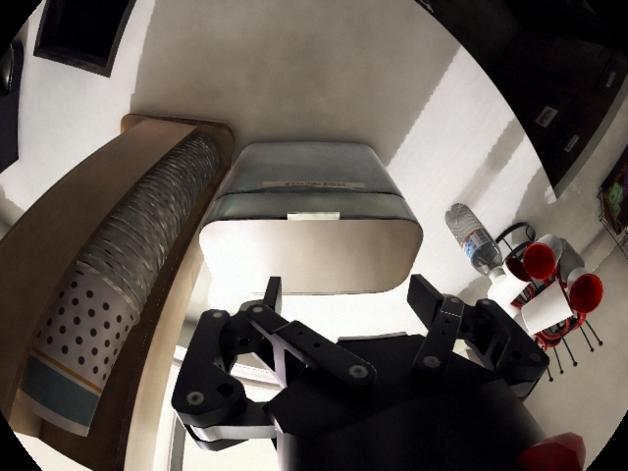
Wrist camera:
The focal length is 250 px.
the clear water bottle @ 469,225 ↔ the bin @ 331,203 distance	0.340 m
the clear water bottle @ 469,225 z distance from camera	0.422 m
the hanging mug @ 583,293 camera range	0.331 m
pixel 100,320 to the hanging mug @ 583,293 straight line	0.836 m
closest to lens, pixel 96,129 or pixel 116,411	Pixel 116,411
